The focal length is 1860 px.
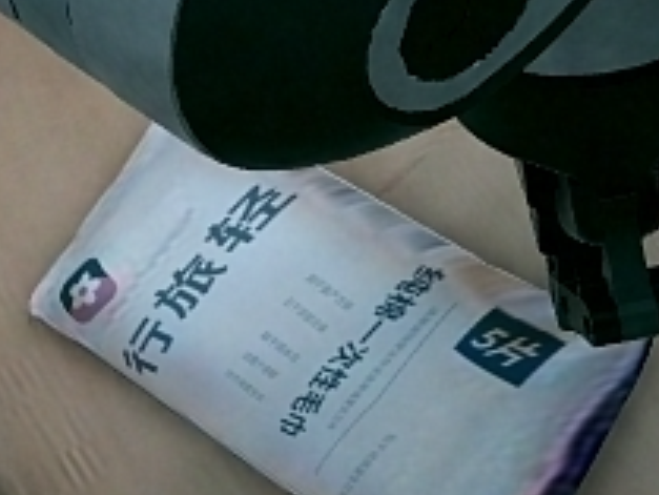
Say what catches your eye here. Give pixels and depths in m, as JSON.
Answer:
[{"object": "white pack", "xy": [275, 364], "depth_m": 0.608}]

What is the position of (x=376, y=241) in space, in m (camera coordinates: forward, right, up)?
(0.619, 0.015, 0.002)

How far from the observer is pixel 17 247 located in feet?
2.123

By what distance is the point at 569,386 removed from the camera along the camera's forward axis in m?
0.604

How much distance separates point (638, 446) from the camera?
604mm

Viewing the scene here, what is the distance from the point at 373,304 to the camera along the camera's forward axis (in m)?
0.611

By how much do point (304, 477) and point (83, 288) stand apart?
0.098 metres

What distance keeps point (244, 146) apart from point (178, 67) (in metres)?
0.023

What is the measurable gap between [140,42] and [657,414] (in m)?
0.341

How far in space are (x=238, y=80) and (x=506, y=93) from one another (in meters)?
0.156

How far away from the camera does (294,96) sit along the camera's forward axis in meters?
0.308

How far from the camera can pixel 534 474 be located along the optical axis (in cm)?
59.4

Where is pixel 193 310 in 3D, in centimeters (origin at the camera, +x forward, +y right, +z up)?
(61.6, -4.5, -2.1)

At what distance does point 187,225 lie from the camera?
0.625 meters

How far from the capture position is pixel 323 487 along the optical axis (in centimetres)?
59.8
